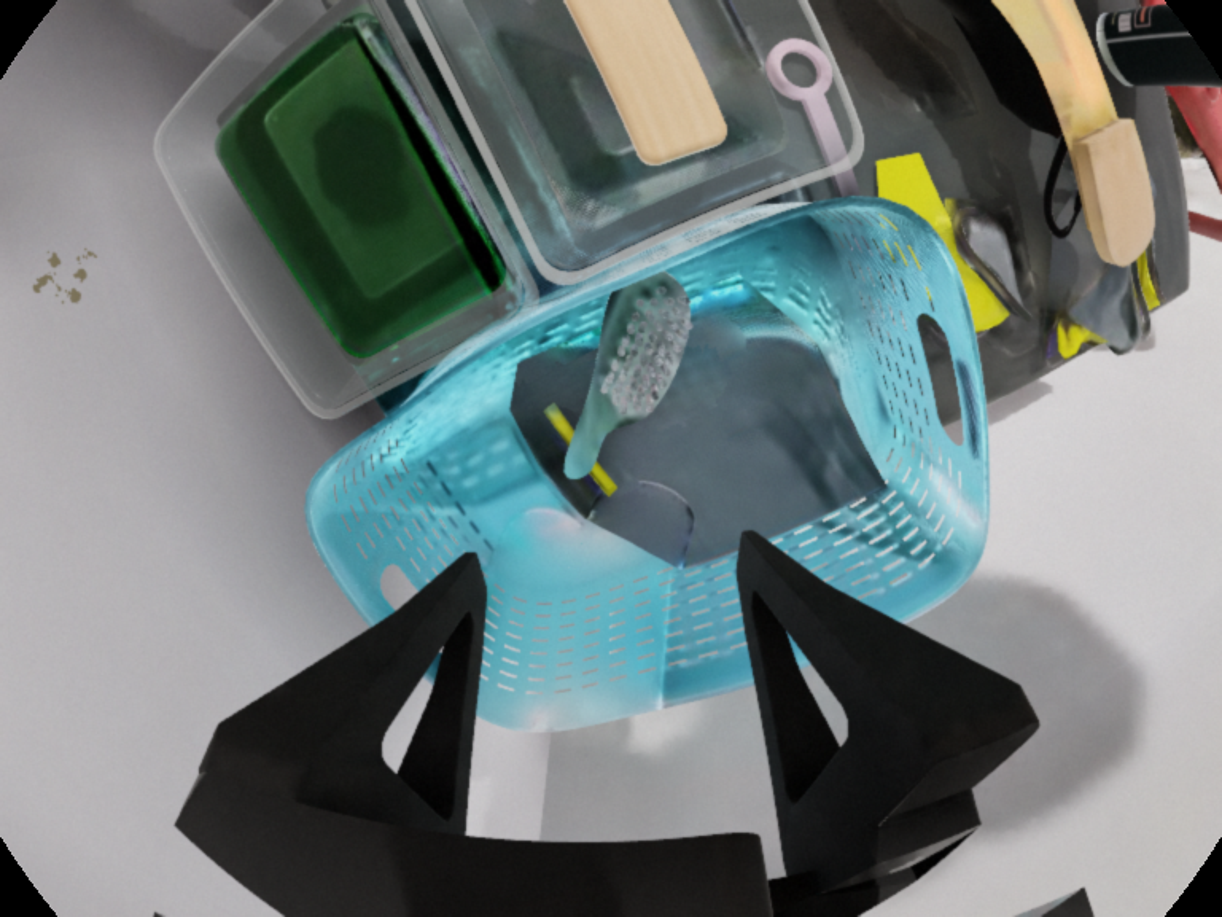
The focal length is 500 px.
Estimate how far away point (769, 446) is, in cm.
23.8
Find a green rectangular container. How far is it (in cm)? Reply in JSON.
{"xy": [339, 153], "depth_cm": 17.0}
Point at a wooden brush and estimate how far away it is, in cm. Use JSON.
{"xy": [654, 117], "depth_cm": 15.5}
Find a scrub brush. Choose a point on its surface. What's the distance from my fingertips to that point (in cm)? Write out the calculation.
Where the fingertips would meet: at (608, 562), depth ~ 11.8 cm
Scrub brush: at (635, 323), depth ~ 20.5 cm
Ahead = object depth - fingertip depth = 20.5 - 11.8 = 8.7 cm
Right of the fingertips ~ 1.1 cm
Down from the fingertips ~ -8.2 cm
Straight-line distance = sqrt(ahead**2 + right**2 + down**2) = sqrt(8.7**2 + 1.1**2 + (-8.2)**2) = 12.0 cm
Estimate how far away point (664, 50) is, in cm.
14.1
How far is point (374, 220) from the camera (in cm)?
18.7
